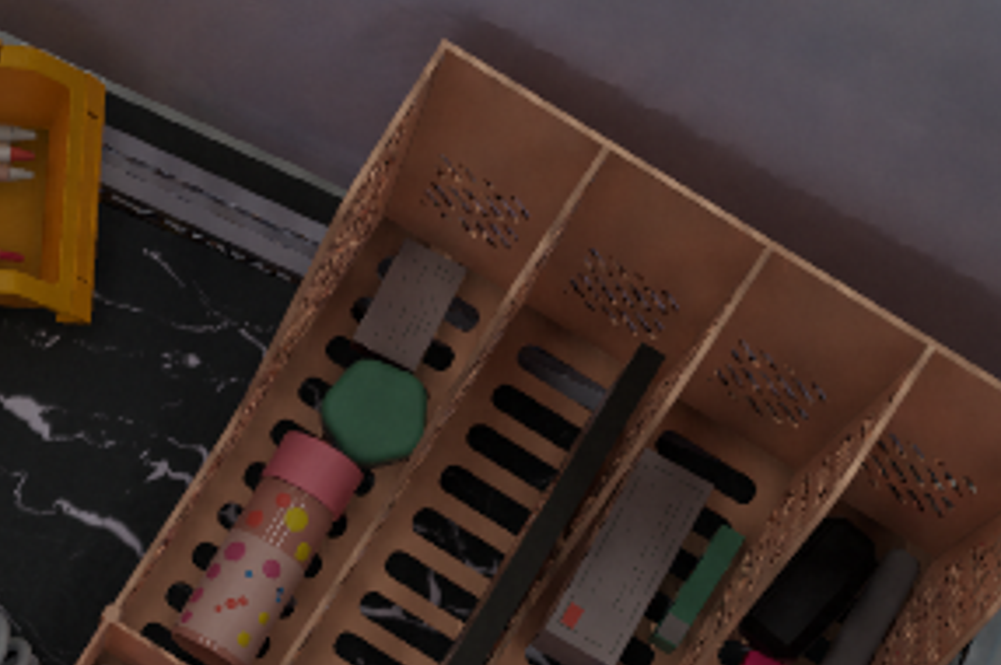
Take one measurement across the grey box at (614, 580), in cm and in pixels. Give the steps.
Actual size ≈ 11.1 cm
Edge pixels: (567, 664), (679, 465)
Apparent size = sqrt((679 - 567)^2 + (664 - 465)^2) = 228 px
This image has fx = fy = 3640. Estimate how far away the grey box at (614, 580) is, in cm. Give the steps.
Depth = focal length * actual size / apparent size = 3640 * 11.1 / 228 = 177.2 cm
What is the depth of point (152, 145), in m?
1.921
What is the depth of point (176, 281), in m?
1.826
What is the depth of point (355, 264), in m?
1.827
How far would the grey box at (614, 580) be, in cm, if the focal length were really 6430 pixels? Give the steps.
Depth = focal length * actual size / apparent size = 6430 * 11.1 / 228 = 313.0 cm
